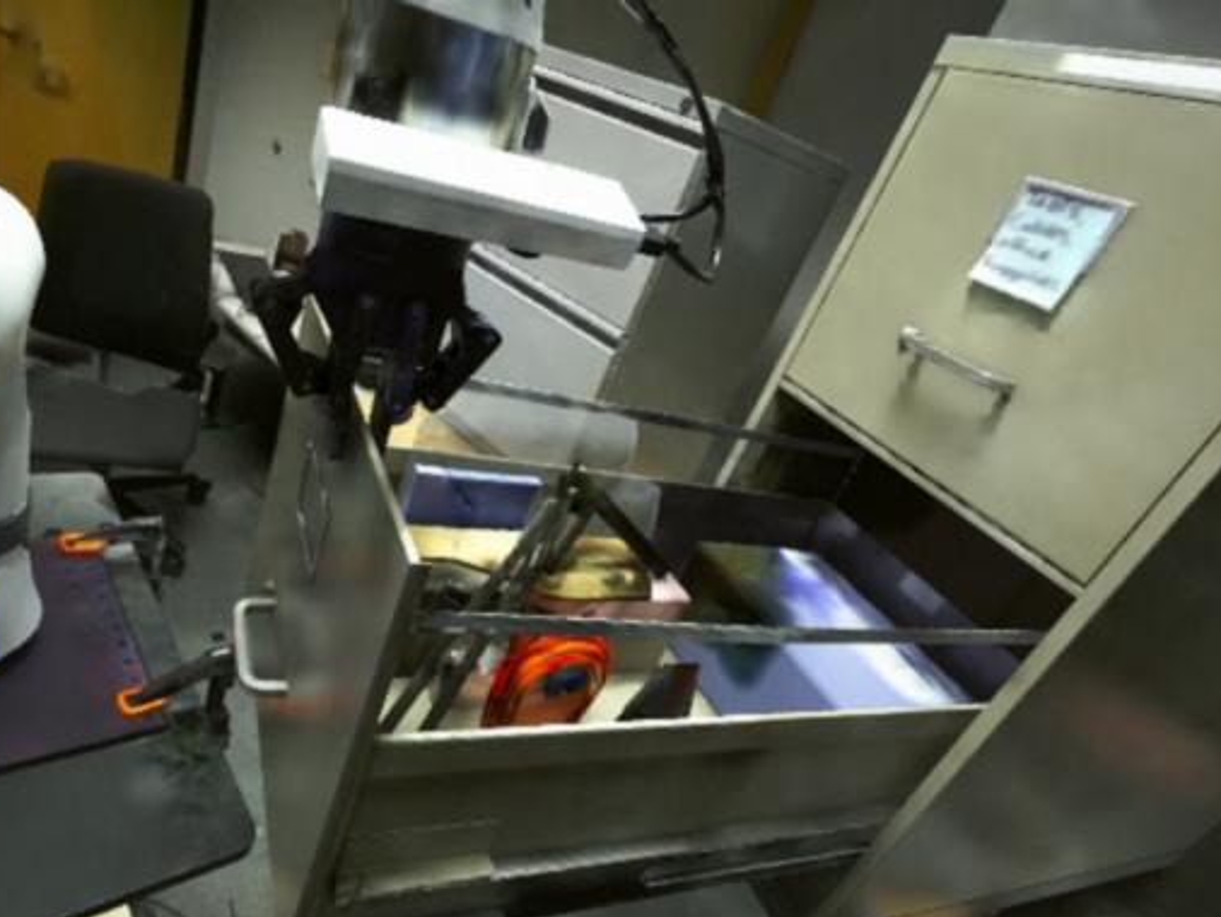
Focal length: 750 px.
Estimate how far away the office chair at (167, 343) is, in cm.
200.3
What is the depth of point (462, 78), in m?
0.309
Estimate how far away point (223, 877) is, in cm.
149.3
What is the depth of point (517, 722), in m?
0.585
